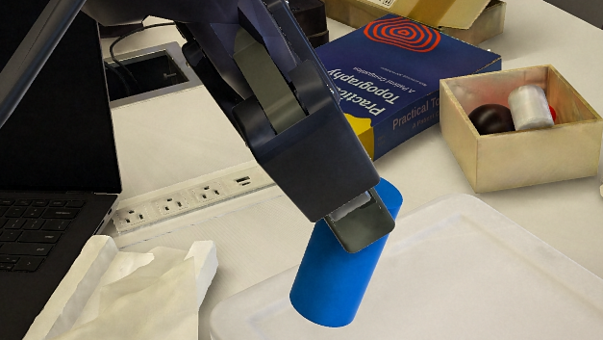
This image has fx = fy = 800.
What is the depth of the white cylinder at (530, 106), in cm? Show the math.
Real size ~ 3.4 cm
Edges: (510, 112), (547, 102)
Size in the image = sqrt((547 - 510)**2 + (112 - 102)**2) = 38 px
Depth = focal length * real size / size in the image = 800 * 3.4 / 38 = 71.6 cm
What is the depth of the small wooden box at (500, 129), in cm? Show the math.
Real size ~ 15.7 cm
Edges: (443, 138), (600, 115)
Size in the image = sqrt((600 - 443)**2 + (138 - 115)**2) = 159 px
Depth = focal length * real size / size in the image = 800 * 15.7 / 159 = 79.0 cm
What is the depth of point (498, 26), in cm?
105.3
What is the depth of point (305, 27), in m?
1.016
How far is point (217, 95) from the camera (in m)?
0.253
